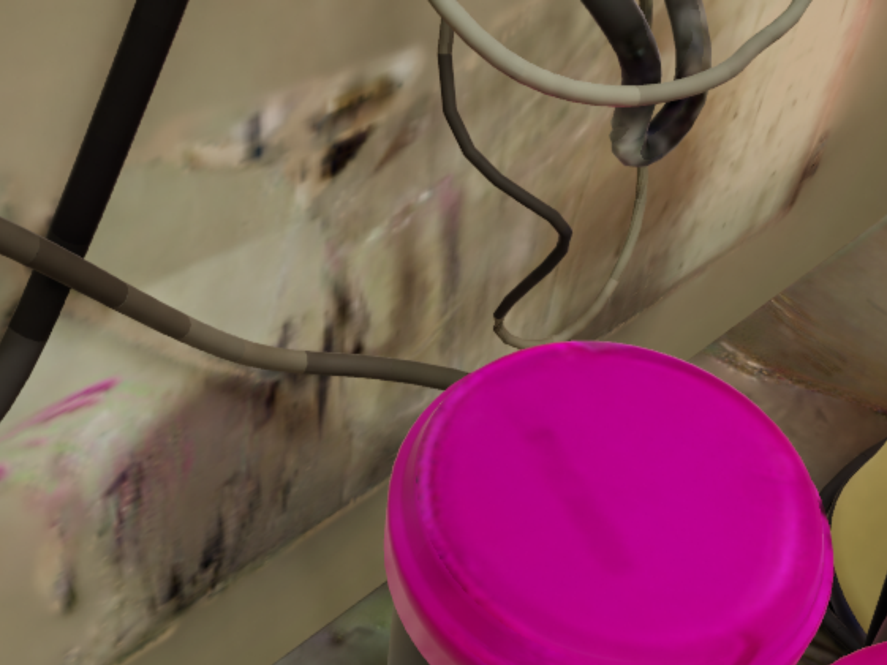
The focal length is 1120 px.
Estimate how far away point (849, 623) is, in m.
0.532
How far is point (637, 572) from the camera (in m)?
0.289
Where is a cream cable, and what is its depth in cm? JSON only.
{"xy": [476, 40], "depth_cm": 30.7}
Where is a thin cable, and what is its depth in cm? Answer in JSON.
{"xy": [502, 182], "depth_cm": 44.0}
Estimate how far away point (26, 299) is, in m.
0.391
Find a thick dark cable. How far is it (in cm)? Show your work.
Position in the image: (136, 49)
Opposite edges: (93, 112), (137, 130)
Size in pixels = √((137 − 93)² + (130 − 112)²) = 48 px
True size ≈ 1.4 cm
Distance from the camera = focal length × true size ÷ size in pixels = 1120 × 1.4 ÷ 48 = 32.7 cm
